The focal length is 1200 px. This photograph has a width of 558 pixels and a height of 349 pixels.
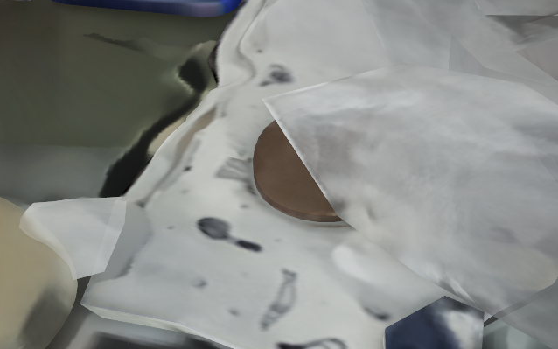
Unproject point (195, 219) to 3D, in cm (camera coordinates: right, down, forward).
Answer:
(-5.3, 2.8, 75.5)

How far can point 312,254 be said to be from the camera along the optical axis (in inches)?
28.78

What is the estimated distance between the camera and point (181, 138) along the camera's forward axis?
798 millimetres

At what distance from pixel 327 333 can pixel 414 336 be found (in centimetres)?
5.3

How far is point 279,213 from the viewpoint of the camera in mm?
761

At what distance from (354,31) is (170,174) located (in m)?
0.16

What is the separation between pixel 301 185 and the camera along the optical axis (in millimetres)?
766

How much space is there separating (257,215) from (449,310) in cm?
14.0

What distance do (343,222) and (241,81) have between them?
0.14 m

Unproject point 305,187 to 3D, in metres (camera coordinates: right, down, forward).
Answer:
(0.017, 0.008, 0.765)

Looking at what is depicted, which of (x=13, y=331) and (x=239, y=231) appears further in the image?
(x=239, y=231)

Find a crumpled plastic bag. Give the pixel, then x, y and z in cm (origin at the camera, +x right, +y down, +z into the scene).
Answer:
(479, 149), at (12.0, -1.5, 71.8)

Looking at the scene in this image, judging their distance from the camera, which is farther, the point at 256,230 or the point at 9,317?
the point at 256,230

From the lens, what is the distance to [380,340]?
70.2 centimetres

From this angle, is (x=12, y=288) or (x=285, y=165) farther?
(x=285, y=165)

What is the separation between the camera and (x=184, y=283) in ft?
2.37

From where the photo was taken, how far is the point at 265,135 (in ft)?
2.61

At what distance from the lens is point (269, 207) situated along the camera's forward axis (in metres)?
0.76
